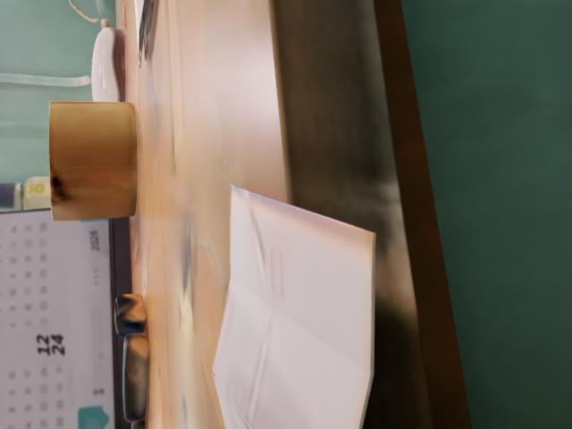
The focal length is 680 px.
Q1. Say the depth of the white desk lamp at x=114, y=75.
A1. 63.2 centimeters

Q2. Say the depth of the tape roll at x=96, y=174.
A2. 51.6 centimeters

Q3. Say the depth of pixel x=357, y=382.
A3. 10.6 centimeters

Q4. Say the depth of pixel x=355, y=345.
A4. 10.8 centimeters

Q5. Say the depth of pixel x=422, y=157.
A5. 77.6 centimeters

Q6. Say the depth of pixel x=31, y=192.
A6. 64.9 centimeters

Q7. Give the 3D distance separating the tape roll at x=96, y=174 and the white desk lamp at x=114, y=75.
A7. 15.3 centimeters

